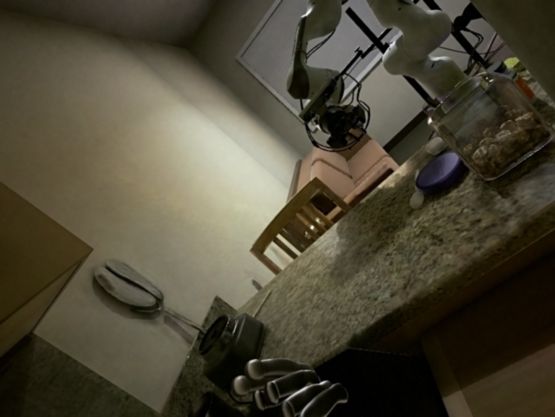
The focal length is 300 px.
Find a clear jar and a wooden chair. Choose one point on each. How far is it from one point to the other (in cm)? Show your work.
Clear jar: pixel (485, 132), depth ~ 50.4 cm
Wooden chair: pixel (297, 203), depth ~ 142.9 cm
Offset across the image ~ 27.1 cm
Depth offset = 142.9 - 50.4 = 92.5 cm
Straight-line distance = sqrt(offset across the image**2 + depth offset**2) = sqrt(27.1**2 + 92.5**2) = 96.4 cm
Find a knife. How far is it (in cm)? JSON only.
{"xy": [281, 368], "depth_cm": 35.8}
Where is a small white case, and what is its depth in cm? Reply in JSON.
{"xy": [438, 142], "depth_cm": 76.2}
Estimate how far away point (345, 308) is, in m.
0.639
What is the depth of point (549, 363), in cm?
38.1
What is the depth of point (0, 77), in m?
1.218
